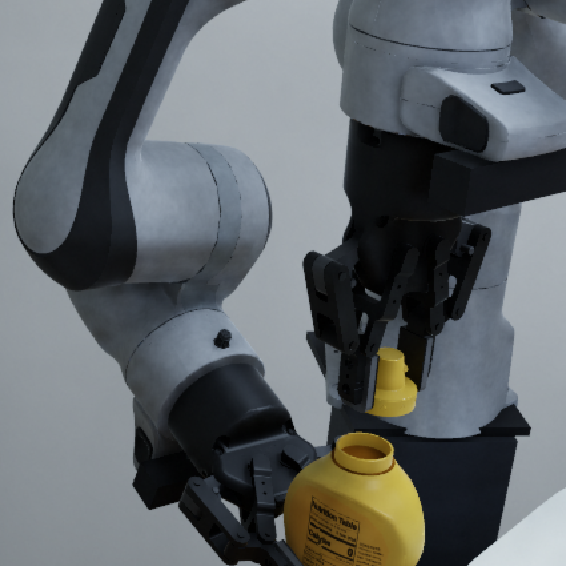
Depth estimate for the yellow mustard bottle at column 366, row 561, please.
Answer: Maybe 83.3 cm.
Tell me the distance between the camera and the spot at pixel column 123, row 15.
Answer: Depth: 85.9 cm.
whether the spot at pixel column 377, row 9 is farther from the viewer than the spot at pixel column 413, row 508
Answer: No
